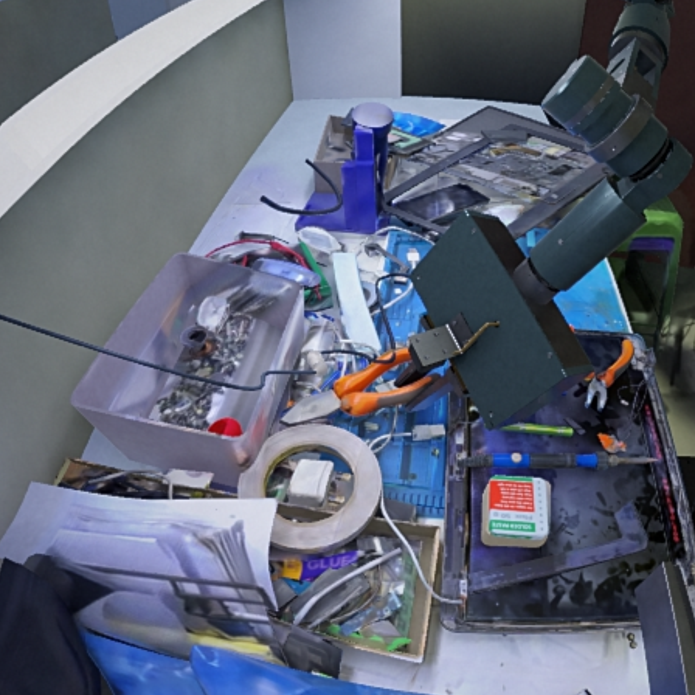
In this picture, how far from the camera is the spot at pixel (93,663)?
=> That's 30.4 centimetres.
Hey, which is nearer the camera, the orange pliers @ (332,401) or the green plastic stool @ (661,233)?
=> It's the orange pliers.
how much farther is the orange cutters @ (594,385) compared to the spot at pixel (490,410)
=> About 10.7 centimetres further away.
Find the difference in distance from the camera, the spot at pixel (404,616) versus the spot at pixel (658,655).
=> The gap is 23.3 centimetres.
